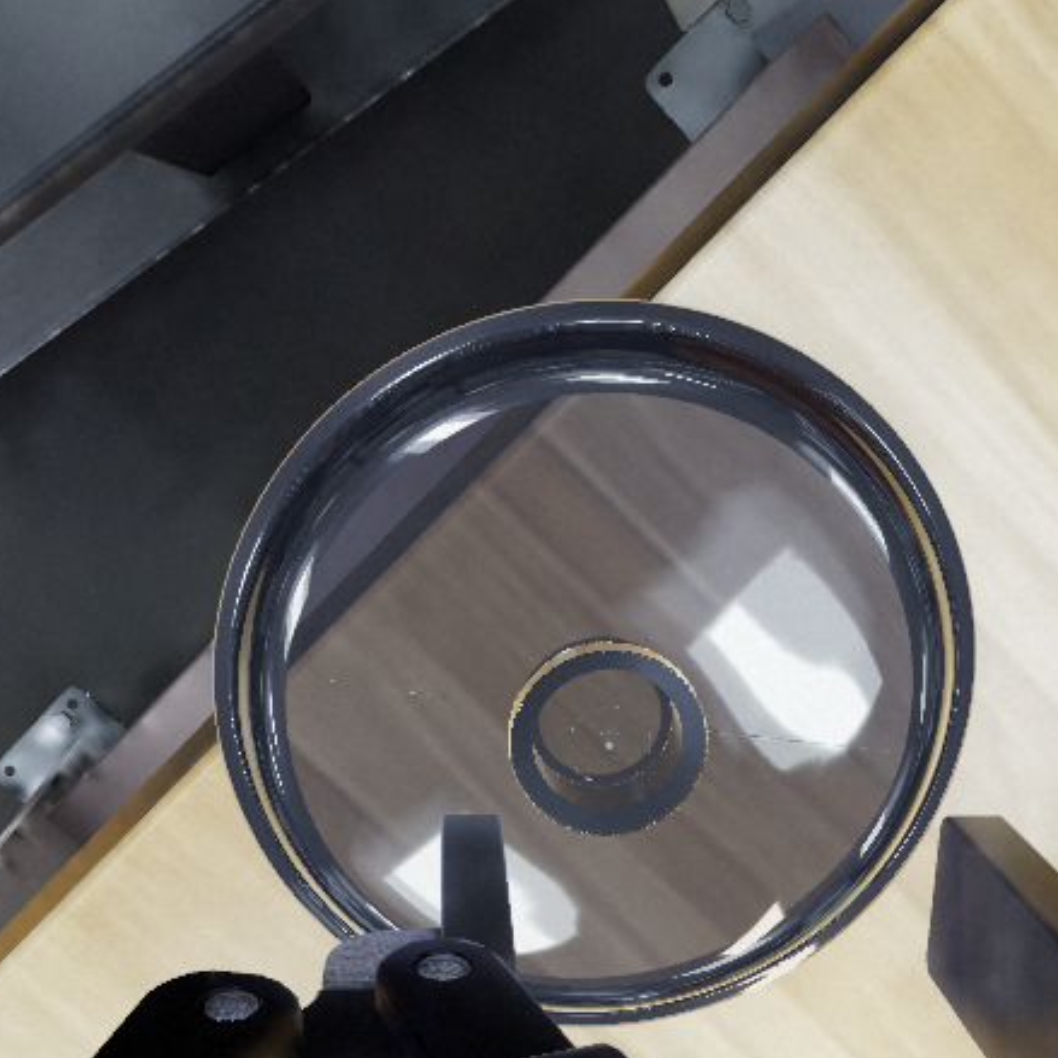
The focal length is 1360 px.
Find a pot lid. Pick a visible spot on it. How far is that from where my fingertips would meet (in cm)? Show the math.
Where the fingertips would meet: at (711, 874), depth ~ 17.1 cm
Pot lid: at (514, 644), depth ~ 20.7 cm
Ahead = object depth - fingertip depth = 20.7 - 17.1 = 3.6 cm
Right of the fingertips ~ -2.2 cm
Down from the fingertips ~ -3.0 cm
Total distance = sqrt(ahead**2 + right**2 + down**2) = sqrt(3.6**2 + (-2.2)**2 + (-3.0)**2) = 5.2 cm
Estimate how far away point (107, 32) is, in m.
0.156
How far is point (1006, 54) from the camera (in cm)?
19.6
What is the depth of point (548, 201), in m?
0.899
